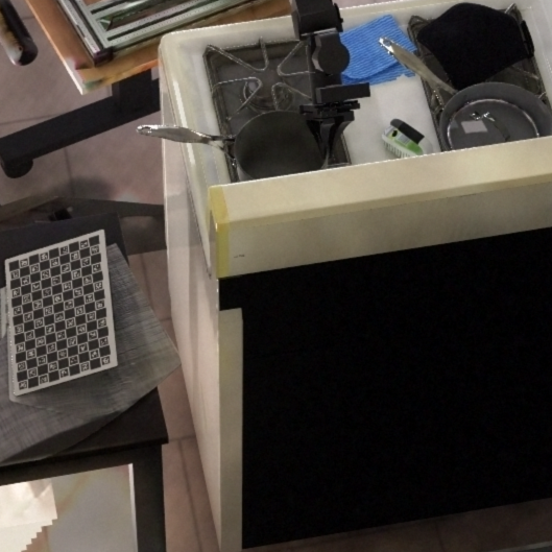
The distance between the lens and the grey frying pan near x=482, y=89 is 4.59 m.
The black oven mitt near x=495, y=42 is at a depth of 4.66 m.
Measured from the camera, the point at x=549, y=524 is 5.20 m away.
